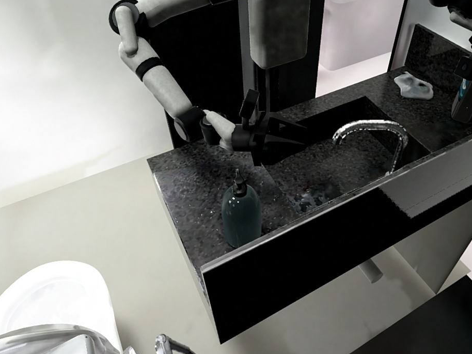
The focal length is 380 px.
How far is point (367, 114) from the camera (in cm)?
117.8
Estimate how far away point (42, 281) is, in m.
1.19
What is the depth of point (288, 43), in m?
1.13
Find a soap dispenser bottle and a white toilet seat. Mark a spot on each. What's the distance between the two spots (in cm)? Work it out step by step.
Soap dispenser bottle: pixel (242, 230), depth ≈ 72.2 cm
White toilet seat: pixel (19, 331), depth ≈ 66.2 cm
Difference across the image ≈ 41.8 cm
Depth difference = 72.2 - 66.2 = 6.0 cm
Distance = √(difference across the image² + depth difference²) = √(41.8² + 6.0²) = 42.2 cm
